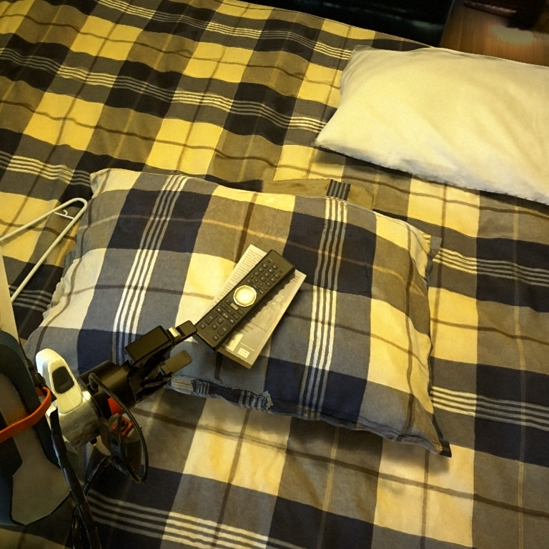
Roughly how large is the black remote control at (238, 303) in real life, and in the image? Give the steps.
True span ≈ 18.9 cm
Endpoints: (199, 343), (284, 258)
Span in pixels = sqrt((284 - 199)^2 + (343 - 258)^2) = 120 px
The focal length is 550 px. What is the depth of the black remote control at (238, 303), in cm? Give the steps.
Distance from the camera = focal length * true span / span in pixels = 550 * 18.9 / 120 = 86.6 cm
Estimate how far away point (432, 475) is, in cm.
89.9
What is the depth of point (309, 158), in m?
1.274
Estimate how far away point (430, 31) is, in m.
2.107
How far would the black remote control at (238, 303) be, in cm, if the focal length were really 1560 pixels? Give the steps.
Distance from the camera = focal length * true span / span in pixels = 1560 * 18.9 / 120 = 245.7 cm
